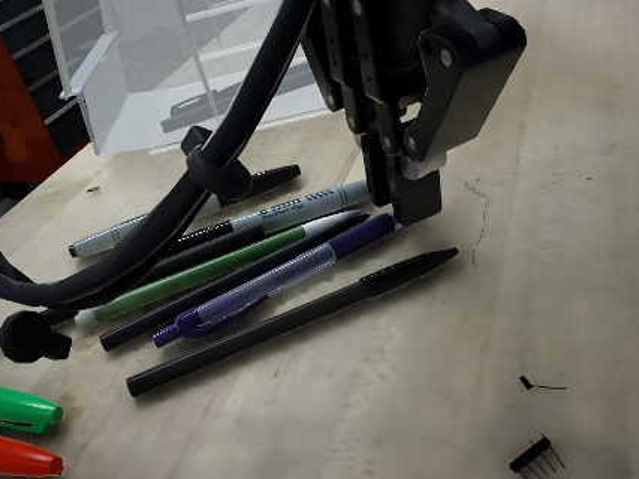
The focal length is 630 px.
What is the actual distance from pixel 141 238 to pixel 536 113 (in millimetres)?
321

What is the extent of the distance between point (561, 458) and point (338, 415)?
0.074 m

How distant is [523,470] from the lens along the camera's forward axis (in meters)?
0.193

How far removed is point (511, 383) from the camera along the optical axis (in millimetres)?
220

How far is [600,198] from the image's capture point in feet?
0.968

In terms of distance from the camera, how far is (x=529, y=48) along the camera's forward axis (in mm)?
452

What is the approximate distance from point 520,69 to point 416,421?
0.294 metres

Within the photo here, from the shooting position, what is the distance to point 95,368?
27.0 cm

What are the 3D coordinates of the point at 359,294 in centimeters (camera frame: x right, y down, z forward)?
(1.7, 2.3, 26.4)

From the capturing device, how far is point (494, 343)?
0.237 m

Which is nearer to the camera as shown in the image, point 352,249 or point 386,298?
point 386,298

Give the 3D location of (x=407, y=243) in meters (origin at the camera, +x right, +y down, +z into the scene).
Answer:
(0.042, 0.002, 0.297)

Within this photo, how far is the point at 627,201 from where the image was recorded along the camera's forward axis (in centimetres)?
28.9

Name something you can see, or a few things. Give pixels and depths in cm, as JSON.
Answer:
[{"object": "black capped grey marker", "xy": [282, 211], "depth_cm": 32.1}, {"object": "pin header", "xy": [546, 442], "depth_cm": 19.6}, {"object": "green pen", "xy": [265, 247], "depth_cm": 30.6}, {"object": "black pen", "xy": [328, 303], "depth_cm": 26.2}, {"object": "purple pen", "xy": [213, 313], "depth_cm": 27.1}]

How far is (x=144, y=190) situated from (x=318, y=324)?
18.6 cm

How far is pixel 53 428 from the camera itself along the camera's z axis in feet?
0.809

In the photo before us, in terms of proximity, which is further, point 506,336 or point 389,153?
point 389,153
